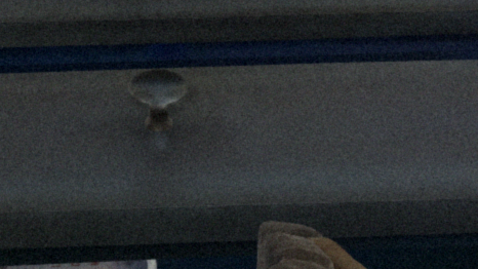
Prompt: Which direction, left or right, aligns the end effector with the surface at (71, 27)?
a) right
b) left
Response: b) left

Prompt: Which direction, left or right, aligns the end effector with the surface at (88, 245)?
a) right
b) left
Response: b) left

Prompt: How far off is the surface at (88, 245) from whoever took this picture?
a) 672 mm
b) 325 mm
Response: b) 325 mm

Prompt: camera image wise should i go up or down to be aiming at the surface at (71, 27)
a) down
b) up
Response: b) up

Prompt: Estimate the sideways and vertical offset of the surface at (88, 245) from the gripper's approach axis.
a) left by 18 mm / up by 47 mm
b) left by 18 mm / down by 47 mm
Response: b) left by 18 mm / down by 47 mm

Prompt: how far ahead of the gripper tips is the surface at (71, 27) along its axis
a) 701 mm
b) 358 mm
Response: b) 358 mm

